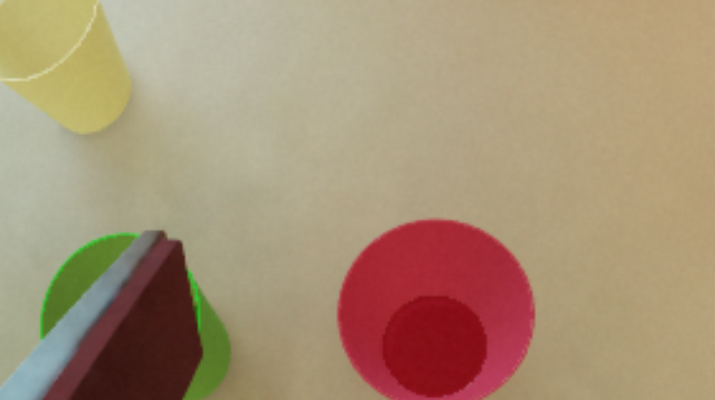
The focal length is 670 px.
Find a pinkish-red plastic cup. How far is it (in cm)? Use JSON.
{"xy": [399, 330], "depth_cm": 32.8}
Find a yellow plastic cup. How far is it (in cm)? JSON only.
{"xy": [51, 72], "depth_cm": 30.2}
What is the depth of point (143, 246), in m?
0.09
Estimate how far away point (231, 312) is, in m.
0.33
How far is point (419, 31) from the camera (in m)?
0.41
